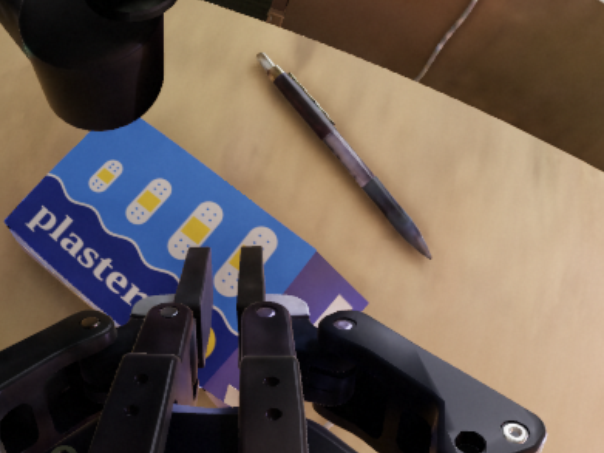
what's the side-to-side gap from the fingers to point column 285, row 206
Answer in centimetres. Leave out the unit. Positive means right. 2.4
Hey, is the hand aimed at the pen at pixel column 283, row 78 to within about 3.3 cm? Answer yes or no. no
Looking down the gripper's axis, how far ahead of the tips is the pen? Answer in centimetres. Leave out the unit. 12.1
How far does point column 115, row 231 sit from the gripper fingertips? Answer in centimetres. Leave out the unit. 5.4
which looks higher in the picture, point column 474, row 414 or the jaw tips the jaw tips
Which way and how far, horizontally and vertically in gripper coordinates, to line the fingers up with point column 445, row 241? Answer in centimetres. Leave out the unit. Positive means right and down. [10.9, 2.8]
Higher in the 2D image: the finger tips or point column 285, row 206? point column 285, row 206
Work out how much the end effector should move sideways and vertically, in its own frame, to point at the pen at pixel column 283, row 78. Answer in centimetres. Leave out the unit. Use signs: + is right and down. [2.4, -5.0]
